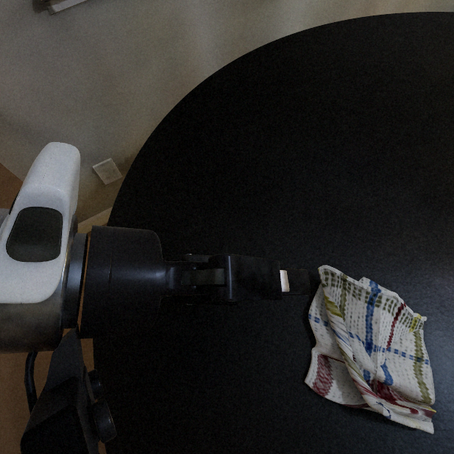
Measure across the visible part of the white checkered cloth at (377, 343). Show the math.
Real size ~ 12.8 cm
Endpoints: (357, 408), (394, 292)
Apparent size = sqrt((394 - 357)**2 + (408 - 292)**2) = 122 px
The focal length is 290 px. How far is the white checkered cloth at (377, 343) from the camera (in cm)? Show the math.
Distance from the camera = focal length * real size / apparent size = 290 * 12.8 / 122 = 30.4 cm
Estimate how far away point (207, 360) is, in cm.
34.3
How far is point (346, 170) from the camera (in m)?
0.444
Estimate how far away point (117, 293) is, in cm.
17.2
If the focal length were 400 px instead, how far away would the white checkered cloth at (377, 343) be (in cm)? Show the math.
Distance from the camera = focal length * real size / apparent size = 400 * 12.8 / 122 = 42.0 cm
